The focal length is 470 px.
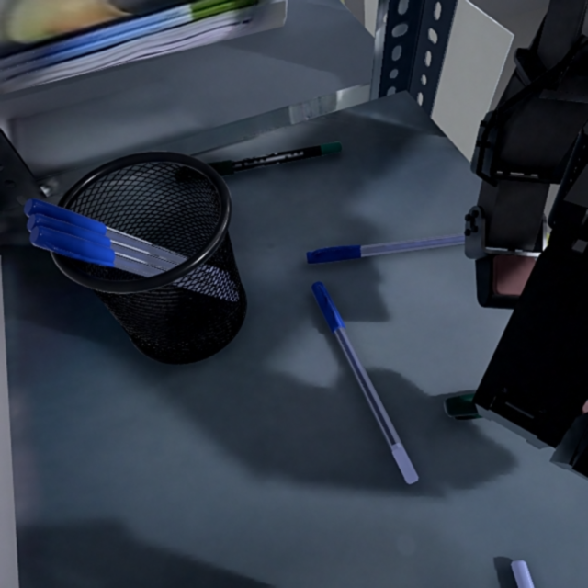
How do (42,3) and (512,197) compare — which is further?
(42,3)

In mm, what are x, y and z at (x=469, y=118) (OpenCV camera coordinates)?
(147, -148, 394)

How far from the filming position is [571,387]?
0.451 feet

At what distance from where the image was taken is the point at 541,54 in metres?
0.21

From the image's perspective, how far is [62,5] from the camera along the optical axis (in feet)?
1.41

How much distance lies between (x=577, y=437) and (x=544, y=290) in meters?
0.07

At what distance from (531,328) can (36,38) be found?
1.493 feet

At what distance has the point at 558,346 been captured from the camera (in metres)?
0.14

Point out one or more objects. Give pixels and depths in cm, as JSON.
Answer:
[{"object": "blue-capped pen", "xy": [38, 238], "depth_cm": 20.9}, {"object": "round black mesh pen holder", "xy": [158, 335], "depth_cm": 26.9}]

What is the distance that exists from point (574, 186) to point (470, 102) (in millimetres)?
302

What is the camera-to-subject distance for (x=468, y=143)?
0.41 metres

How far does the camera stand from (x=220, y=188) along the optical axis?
0.25m

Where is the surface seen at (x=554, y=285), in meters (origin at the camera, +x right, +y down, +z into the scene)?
(0.072, -0.002, 0.129)

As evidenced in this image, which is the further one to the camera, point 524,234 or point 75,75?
point 75,75

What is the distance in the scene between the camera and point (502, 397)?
0.17 meters

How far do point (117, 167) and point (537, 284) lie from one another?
0.731ft

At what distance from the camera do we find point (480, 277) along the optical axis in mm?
251

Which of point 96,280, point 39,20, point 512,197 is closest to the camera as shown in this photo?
point 96,280
